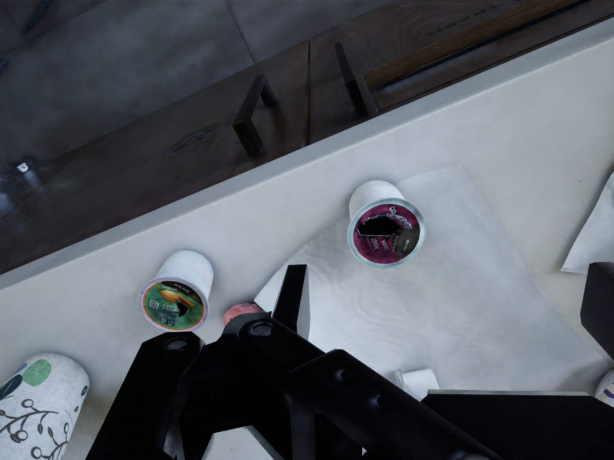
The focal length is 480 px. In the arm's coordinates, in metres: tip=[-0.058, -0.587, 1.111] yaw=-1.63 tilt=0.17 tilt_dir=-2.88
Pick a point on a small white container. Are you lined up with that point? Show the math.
Small white container: at (186, 309)
Spot straight below the gripper: (332, 14)
Gap right in the image ≈ -0.138 m
Gap up in the image ≈ -0.116 m
Image right, in the arm's axes = (cos(yaw), sin(yaw)) = (cos(-1.63), sin(-1.63)) = (-0.059, -0.998)
Image up, in the arm's axes = (-sin(yaw), cos(yaw)) = (0.998, -0.059)
Move = gap right · image right + gap up · image up = -0.138 · (-0.059, -0.998) + (-0.116) · (0.998, -0.059) = (-0.108, 0.145) m
Goal = tip + move = (-0.058, -0.587) + (-0.108, 0.145) = (-0.166, -0.442) m
Distance to move = √((-0.108)² + 0.145²) = 0.181 m
Lined up (within 0.02 m)? 0.181 ≥ 0.02, so no
